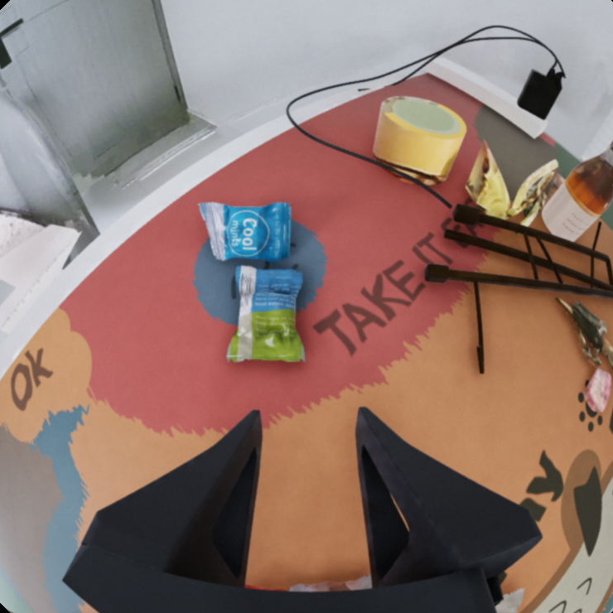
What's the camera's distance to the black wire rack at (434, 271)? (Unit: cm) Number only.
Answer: 17.4
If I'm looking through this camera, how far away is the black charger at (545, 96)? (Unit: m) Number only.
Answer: 0.235
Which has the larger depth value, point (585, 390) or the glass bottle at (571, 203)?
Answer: glass bottle at (571, 203)
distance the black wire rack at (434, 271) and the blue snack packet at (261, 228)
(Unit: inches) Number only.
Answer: 4.4
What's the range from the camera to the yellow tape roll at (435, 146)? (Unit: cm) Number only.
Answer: 19.0
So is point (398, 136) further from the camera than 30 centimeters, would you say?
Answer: no
